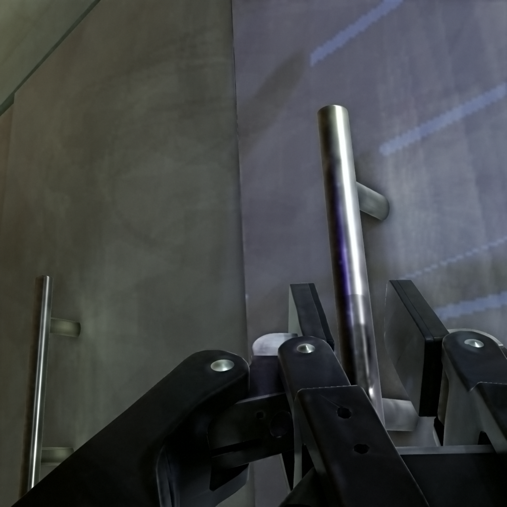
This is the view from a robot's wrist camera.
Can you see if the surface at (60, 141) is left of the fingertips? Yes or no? Yes
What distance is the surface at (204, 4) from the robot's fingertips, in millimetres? Estimated at 250 millimetres.
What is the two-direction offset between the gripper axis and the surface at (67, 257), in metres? Move the gripper 0.152 metres left and 0.068 metres down.
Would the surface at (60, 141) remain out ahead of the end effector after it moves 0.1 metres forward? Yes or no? Yes
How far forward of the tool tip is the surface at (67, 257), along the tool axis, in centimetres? Close to 23.5 centimetres.
